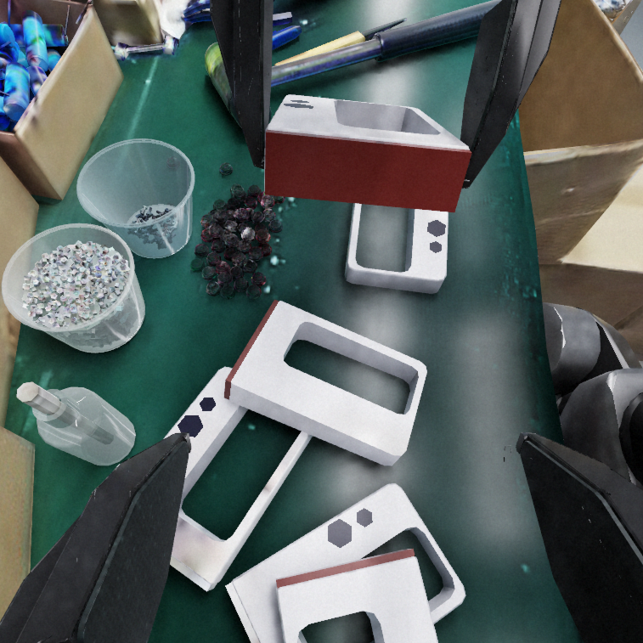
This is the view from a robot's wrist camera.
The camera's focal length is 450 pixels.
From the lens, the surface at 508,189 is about 359 millimeters away.
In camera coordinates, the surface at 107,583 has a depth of 64 millimeters.
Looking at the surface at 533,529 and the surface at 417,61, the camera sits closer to the surface at 533,529.
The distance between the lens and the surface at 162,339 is 285 millimeters.
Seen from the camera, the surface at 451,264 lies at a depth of 323 millimeters.
